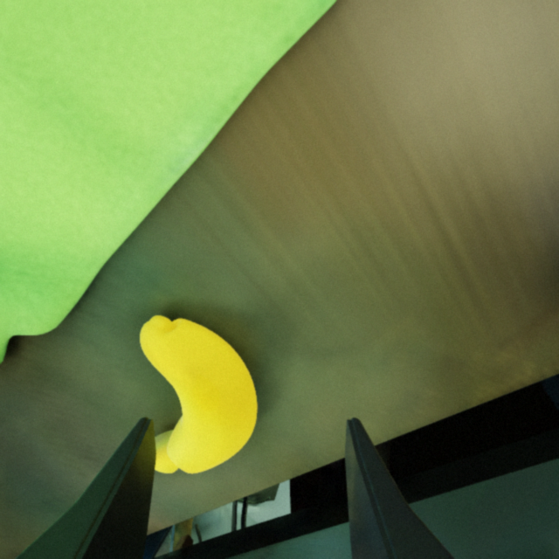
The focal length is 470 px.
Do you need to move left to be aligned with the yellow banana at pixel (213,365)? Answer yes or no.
yes
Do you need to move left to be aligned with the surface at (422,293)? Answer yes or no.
no
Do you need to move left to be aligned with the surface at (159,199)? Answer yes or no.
yes
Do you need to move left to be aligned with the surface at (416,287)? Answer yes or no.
no
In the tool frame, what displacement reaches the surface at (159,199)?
It's 21 mm to the left, 56 mm up and 13 mm forward in the gripper's frame.
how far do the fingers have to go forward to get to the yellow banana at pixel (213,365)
I'd say 14 mm.
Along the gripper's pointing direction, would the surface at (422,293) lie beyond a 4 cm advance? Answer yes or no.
no
